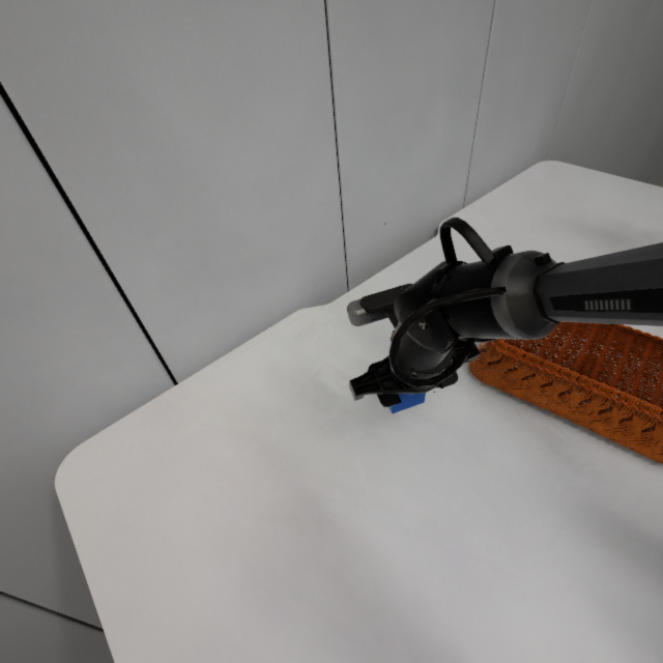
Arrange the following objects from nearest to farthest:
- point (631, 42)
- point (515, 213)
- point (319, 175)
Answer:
point (319, 175) < point (515, 213) < point (631, 42)

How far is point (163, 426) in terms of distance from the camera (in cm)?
61.7

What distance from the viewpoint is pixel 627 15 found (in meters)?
1.06

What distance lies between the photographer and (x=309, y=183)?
0.65 metres

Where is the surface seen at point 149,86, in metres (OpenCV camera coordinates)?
(-0.202, -0.272, 0.443)

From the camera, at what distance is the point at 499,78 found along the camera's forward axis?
842 mm

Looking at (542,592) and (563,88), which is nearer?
(542,592)

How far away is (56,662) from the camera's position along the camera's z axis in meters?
0.85

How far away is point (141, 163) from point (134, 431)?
38.9cm

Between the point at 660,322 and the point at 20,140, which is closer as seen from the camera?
the point at 660,322

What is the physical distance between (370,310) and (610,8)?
1150 millimetres

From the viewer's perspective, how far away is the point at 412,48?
65.4 centimetres

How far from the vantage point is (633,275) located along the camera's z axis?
0.18m

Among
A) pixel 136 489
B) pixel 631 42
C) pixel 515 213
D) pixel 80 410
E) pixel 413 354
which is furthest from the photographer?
pixel 631 42

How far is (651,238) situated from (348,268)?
0.64 m

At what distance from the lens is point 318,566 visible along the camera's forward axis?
18.12 inches

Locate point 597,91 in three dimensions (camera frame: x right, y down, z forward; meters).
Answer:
(0.780, -0.704, 1.172)

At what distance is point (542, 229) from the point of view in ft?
2.95

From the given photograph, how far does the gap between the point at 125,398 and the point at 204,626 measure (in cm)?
34.6

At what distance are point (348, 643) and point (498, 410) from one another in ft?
1.15

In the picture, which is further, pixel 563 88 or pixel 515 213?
pixel 563 88

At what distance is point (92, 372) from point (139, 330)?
8.5 cm

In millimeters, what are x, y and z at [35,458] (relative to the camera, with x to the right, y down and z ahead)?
(-428, 184, 578)
